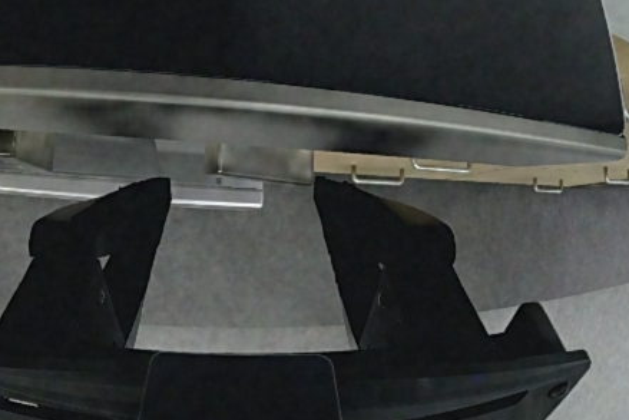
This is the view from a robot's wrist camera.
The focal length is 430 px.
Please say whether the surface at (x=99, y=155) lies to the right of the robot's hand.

no

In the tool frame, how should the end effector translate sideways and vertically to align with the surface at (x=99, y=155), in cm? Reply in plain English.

Go 14.2 cm left and 9.5 cm down.

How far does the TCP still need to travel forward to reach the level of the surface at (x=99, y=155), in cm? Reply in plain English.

Around 19.6 cm forward.

